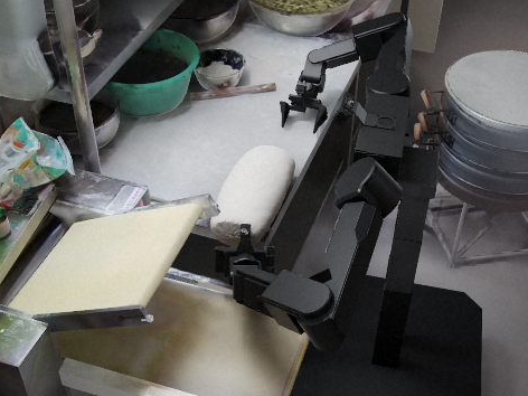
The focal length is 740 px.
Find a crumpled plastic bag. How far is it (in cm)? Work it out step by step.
Position in the image: (34, 149)
Edges: (13, 123), (31, 186)
Size in pixels = sqrt((31 - 13)**2 + (186 - 123)**2) = 66 px
Physical size ~ 16.0 cm
Depth = focal length * physical size / size in pixels = 740 * 16.0 / 66 = 179.4 cm
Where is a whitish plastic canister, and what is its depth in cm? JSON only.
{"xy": [0, 35], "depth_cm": 173.5}
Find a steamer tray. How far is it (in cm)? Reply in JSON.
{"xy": [511, 97], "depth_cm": 262.8}
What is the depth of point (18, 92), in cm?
181.6
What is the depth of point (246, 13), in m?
2.958
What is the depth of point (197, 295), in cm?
188.3
